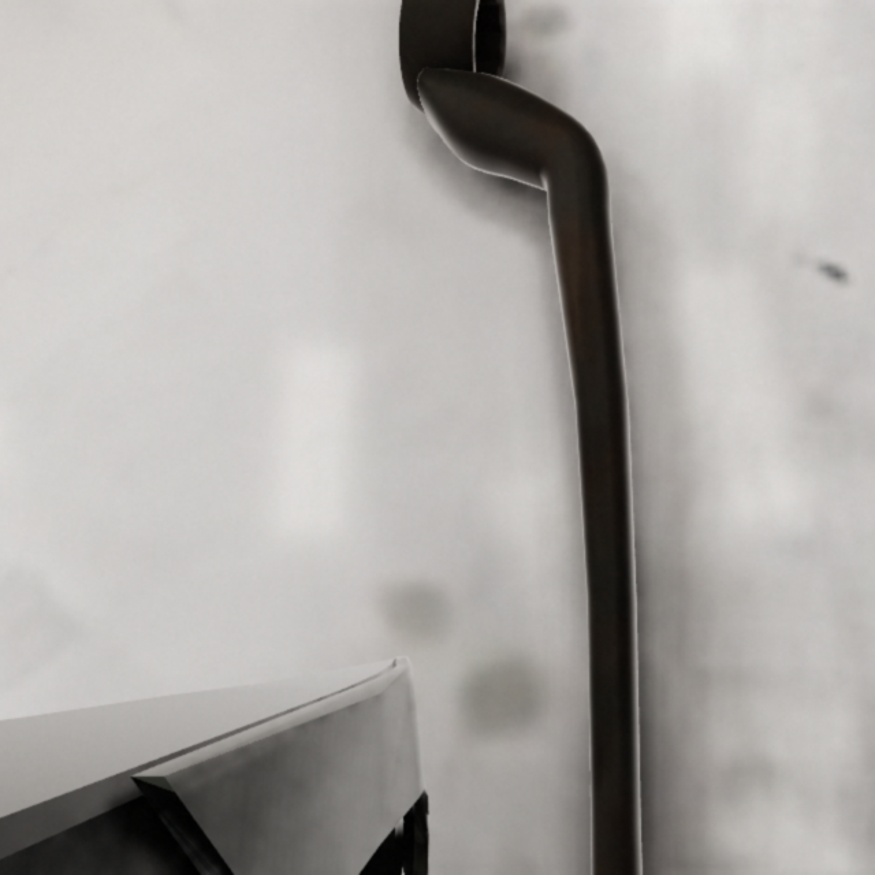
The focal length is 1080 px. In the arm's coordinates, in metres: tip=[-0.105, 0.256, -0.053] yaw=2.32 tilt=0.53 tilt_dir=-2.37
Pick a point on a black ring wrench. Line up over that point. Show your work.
Black ring wrench: pixel (442, 64)
Where the gripper would land: (610, 749)
Offset right in the image ≈ -0.019 m
Offset up in the image ≈ 0.088 m
Image right, in the arm's axes = (cos(yaw), sin(yaw)) = (cos(2.32), sin(2.32)) = (-0.681, 0.732)
Image up, in the arm's axes = (-sin(yaw), cos(yaw)) = (-0.732, -0.681)
Move = offset right · image right + offset up · image up = -0.019 · (-0.681, 0.732) + 0.088 · (-0.732, -0.681) = (-0.051, -0.074) m
New position = tip + move = (-0.105, 0.256) + (-0.051, -0.074) = (-0.156, 0.182) m
Length of the move = √((-0.051)² + (-0.074)²) = 0.090 m
Already lined up (within 0.02 m)? 0.090 ≥ 0.02, so no
